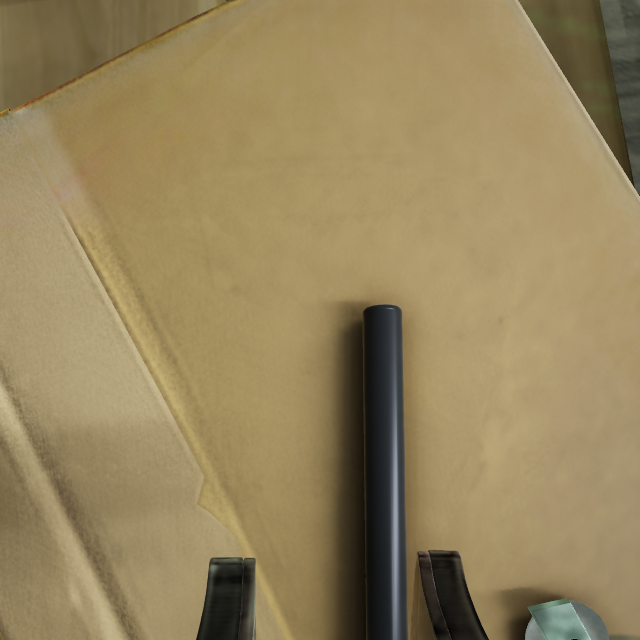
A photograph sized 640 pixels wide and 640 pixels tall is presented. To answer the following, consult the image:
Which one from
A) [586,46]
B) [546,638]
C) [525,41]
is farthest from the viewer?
[586,46]

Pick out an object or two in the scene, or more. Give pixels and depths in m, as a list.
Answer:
- green rectangular block (562,627): 0.159 m

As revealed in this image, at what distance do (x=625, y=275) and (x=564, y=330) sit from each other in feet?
0.074

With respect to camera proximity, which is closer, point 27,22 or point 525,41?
point 525,41

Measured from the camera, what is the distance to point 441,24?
0.608 feet

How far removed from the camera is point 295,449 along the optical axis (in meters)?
0.174

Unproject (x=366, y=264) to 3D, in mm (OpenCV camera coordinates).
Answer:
(13, -15, 178)

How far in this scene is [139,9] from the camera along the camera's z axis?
0.472m

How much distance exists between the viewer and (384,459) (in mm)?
162

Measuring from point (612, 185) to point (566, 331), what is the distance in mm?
43

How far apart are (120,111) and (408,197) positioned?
0.284 feet

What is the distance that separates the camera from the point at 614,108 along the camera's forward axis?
0.451m

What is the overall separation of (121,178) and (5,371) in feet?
0.206

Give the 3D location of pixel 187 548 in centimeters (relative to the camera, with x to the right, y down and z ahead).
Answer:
(-3.5, 6.1, 17.2)

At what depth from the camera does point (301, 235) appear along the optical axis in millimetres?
180

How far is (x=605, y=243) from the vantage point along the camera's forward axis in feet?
0.579

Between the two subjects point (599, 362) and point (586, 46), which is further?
point (586, 46)

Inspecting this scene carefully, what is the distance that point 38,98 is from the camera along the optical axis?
188mm
